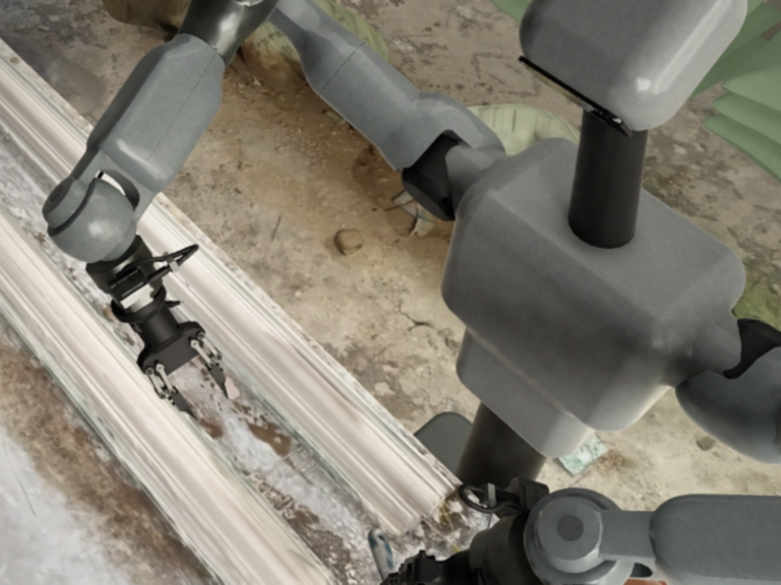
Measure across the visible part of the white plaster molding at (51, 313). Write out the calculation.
Real span ≈ 13.1 cm
Edge pixels: (23, 339), (80, 289)
Span in the image = √((80 − 23)² + (339 − 289)²) = 76 px
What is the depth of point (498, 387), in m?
1.164
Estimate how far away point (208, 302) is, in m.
1.472
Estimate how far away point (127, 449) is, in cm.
130.8
